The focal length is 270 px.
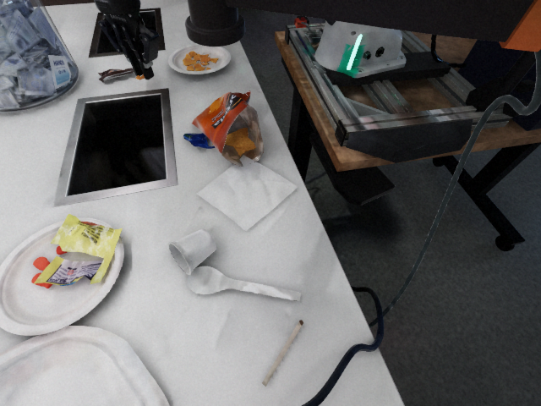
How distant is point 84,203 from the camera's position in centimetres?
41.6

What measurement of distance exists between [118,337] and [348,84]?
66.0 cm

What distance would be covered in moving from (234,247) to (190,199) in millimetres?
113

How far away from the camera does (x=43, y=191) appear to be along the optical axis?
42.6 cm

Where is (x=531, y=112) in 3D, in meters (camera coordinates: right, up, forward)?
(0.169, 0.059, 0.178)

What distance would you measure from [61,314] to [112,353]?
0.304 feet

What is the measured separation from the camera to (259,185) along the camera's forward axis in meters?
0.438

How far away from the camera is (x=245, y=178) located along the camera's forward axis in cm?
45.0

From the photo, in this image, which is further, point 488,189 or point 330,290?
point 488,189

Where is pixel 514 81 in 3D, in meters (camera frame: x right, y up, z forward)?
(0.487, 0.242, 0.546)

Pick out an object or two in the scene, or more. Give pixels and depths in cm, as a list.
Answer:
- plate (173, 60): 65.3 cm
- flat white napkin (248, 195): 42.8 cm
- torn yellow wrapper (95, 243): 35.5 cm
- white plastic spoon (204, 280): 34.9 cm

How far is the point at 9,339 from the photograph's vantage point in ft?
0.996

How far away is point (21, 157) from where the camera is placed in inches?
18.41

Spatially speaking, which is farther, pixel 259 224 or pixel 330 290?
pixel 259 224

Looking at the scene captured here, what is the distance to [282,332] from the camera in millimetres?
318

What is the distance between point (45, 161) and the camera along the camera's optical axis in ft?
1.521

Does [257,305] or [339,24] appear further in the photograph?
[339,24]

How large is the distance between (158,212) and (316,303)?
26.4 centimetres
